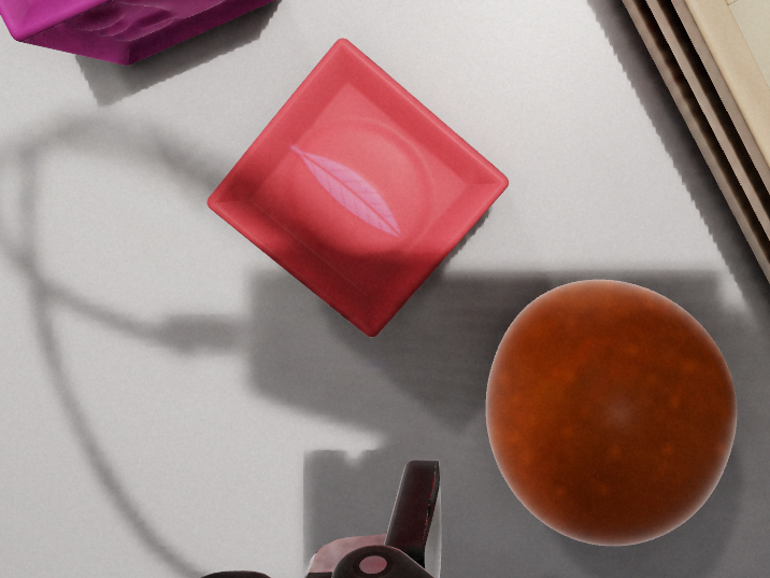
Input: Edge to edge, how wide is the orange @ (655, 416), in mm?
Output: 65 mm
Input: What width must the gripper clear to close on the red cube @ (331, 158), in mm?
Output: 54 mm
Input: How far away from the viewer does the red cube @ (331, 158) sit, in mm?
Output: 182 mm
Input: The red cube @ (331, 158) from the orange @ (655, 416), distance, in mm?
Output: 100 mm
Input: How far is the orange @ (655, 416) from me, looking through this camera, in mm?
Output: 177 mm
